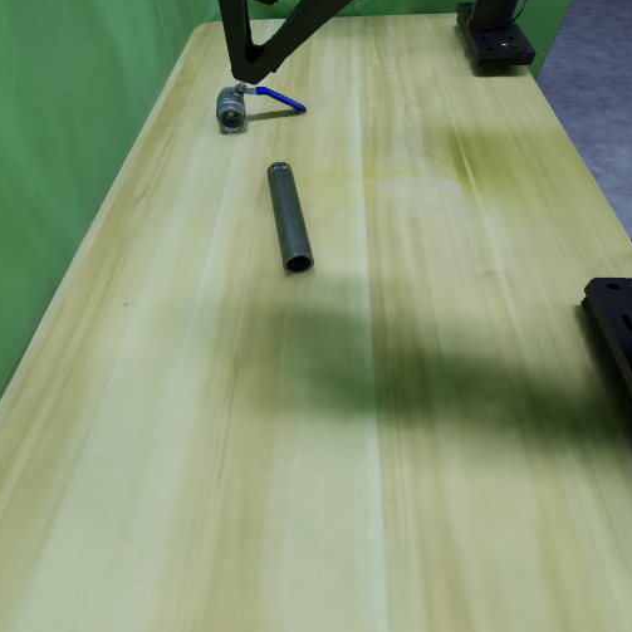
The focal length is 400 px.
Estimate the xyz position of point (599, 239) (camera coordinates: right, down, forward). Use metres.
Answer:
(0.295, -0.086, 0.452)

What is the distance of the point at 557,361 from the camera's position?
1.243 feet

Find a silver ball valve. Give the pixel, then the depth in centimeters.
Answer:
(231, 107), 51.4 centimeters

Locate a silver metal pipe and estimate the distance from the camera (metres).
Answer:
(284, 192), 0.438 metres

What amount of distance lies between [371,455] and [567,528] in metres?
0.132

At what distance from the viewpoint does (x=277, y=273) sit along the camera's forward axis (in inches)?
16.56

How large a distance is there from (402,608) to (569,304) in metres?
0.292

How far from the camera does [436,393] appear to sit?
0.361m

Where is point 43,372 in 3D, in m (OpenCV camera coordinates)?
(-0.251, 0.050, 0.358)

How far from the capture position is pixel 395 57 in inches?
26.22

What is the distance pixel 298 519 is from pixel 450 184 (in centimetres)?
39.7

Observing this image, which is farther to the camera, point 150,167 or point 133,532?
point 150,167

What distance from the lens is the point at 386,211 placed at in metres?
0.469

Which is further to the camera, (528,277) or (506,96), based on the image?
(506,96)

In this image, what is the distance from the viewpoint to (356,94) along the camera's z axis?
60.3cm

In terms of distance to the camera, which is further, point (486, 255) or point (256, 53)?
point (486, 255)

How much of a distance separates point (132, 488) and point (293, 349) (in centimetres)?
16.6

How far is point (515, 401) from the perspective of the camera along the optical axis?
360mm

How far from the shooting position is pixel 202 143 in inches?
21.12
